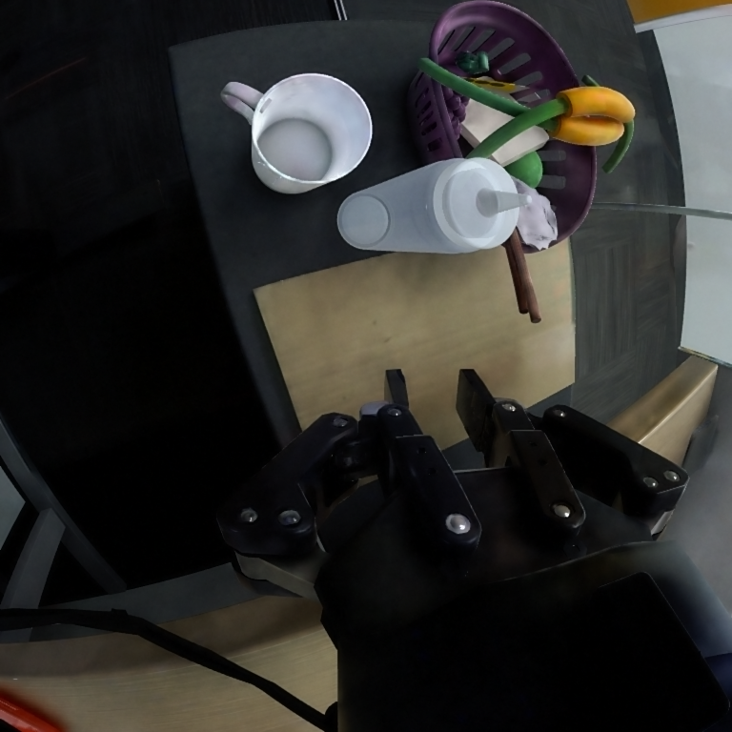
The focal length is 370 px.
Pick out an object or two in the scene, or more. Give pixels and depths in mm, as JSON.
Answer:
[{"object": "chopsticks", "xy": [520, 304], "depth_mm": 226}, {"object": "white mug", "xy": [288, 118], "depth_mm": 243}, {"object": "purple basket", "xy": [566, 111], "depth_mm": 159}, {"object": "clear squeeze bottle", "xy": [452, 212], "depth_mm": 150}]

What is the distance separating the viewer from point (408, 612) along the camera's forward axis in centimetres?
5.8

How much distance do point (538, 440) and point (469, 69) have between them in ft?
0.820

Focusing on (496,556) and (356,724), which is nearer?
(356,724)

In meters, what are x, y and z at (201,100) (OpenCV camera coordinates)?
(-0.128, -0.206, 0.220)

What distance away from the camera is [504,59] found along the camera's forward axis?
244mm

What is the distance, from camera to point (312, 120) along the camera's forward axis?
0.248 meters

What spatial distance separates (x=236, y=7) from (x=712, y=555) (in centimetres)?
130.2

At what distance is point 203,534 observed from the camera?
3.253ft

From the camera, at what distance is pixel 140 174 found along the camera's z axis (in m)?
0.650

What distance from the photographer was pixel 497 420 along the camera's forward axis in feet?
0.394

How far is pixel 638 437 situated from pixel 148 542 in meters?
1.237

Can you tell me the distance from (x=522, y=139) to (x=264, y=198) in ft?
0.751

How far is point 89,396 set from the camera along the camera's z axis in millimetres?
755

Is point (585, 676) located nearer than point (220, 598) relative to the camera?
Yes

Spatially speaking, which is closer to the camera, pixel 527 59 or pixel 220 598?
pixel 527 59

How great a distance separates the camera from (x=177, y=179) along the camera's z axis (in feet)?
2.251

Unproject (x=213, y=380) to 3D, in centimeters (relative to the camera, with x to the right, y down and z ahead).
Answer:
(-37.6, 3.6, 86.6)
